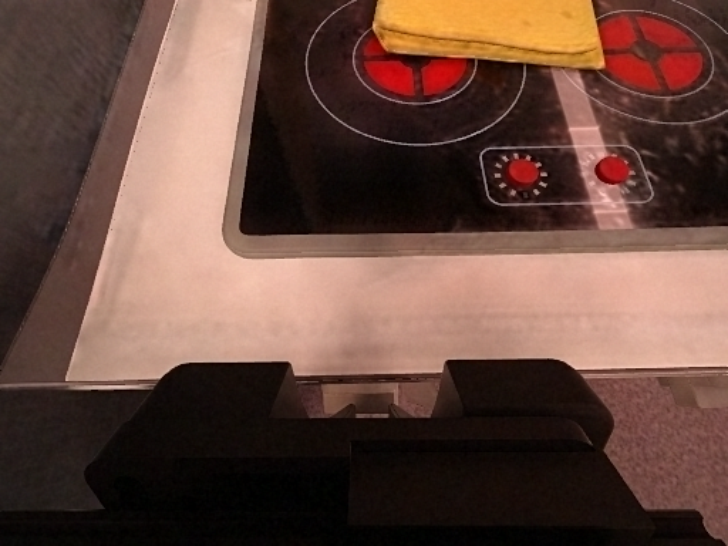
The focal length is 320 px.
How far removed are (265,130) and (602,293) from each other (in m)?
0.15

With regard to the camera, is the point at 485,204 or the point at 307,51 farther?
the point at 307,51

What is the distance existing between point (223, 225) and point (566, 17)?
0.19 metres

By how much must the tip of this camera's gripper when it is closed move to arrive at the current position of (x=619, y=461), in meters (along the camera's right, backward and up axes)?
(0.521, -0.503, -0.321)

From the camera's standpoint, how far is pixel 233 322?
0.387 ft

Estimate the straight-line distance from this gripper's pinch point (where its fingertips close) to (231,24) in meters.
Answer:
0.22

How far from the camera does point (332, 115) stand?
0.14m

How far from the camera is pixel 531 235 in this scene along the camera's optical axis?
12.3cm

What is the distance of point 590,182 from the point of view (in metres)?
0.13

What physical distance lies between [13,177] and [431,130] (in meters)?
0.22

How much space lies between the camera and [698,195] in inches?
5.06

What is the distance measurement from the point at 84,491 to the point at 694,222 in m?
0.36

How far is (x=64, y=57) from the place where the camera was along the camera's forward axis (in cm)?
20.0

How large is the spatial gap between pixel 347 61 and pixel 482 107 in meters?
0.07

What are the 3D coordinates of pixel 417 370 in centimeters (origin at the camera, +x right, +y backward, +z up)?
(1.9, -11.1, -3.4)

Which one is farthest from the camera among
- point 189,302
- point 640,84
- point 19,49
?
point 19,49

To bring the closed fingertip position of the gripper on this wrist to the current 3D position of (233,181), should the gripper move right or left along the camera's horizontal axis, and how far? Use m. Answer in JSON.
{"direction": "left", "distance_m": 0.058}

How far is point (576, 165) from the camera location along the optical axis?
0.441ft

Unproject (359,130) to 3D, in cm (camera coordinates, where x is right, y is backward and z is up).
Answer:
(-0.2, -14.2, 6.4)

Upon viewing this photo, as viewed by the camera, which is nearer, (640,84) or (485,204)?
(485,204)

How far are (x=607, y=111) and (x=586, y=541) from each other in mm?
174

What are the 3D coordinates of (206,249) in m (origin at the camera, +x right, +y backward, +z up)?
(-0.063, -0.128, 0.009)

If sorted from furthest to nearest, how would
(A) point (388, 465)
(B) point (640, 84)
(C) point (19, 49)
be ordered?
1. (C) point (19, 49)
2. (B) point (640, 84)
3. (A) point (388, 465)

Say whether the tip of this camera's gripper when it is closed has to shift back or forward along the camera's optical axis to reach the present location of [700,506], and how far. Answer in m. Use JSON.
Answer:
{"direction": "forward", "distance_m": 0.475}

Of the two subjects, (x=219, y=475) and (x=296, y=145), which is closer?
(x=219, y=475)

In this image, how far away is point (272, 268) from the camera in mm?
125

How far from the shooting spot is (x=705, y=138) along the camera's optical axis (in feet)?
0.45
